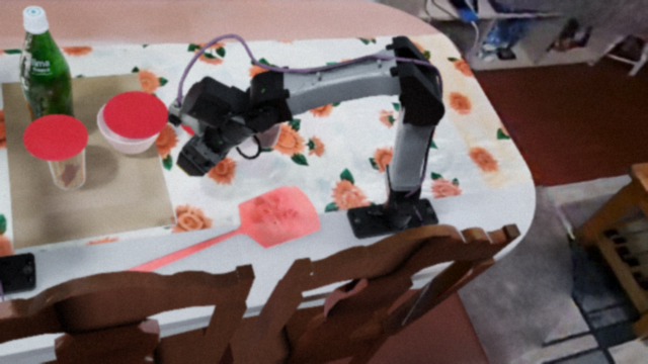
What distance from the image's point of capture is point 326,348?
4.775 feet

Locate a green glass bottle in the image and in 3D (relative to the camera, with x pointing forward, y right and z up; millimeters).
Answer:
(43, 99), at (1056, -502, 147)

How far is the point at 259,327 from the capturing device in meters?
1.13

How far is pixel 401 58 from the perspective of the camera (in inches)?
35.96

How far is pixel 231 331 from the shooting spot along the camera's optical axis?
40.07 inches

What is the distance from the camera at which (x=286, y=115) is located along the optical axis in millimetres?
951

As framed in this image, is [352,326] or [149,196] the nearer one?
[149,196]

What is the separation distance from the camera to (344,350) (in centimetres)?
156.2

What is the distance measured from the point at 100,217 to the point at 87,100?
304 millimetres

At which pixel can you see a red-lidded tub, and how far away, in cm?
(138,105), 120.3 cm

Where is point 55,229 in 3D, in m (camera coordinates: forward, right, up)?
(1.088, -0.495, -0.087)

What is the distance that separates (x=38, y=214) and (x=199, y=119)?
39.1cm

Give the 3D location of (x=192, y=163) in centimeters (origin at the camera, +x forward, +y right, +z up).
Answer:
(105.7, -23.4, 3.3)

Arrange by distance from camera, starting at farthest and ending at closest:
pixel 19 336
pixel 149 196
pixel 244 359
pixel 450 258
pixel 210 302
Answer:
1. pixel 244 359
2. pixel 149 196
3. pixel 450 258
4. pixel 210 302
5. pixel 19 336

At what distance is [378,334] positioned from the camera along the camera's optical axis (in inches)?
59.30

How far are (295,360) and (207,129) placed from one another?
2.282ft

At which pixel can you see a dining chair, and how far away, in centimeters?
[327,329], 127.7 centimeters

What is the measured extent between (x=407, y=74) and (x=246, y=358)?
2.408 ft

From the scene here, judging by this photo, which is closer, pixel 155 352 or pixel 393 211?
pixel 393 211

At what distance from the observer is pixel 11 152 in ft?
3.81

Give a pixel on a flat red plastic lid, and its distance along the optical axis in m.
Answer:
[54,137], 1.033 m
